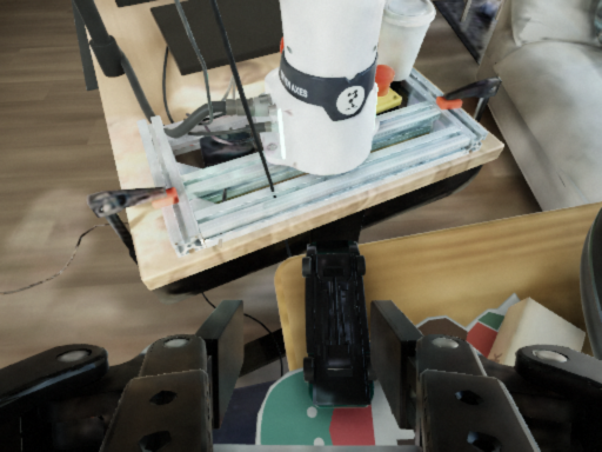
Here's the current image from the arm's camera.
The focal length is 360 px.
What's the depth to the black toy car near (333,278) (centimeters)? 15.2
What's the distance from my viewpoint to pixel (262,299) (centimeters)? 117.8
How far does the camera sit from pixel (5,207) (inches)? 55.8
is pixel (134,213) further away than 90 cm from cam no
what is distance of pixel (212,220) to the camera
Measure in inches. 18.5
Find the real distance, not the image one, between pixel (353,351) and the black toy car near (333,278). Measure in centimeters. 3.1
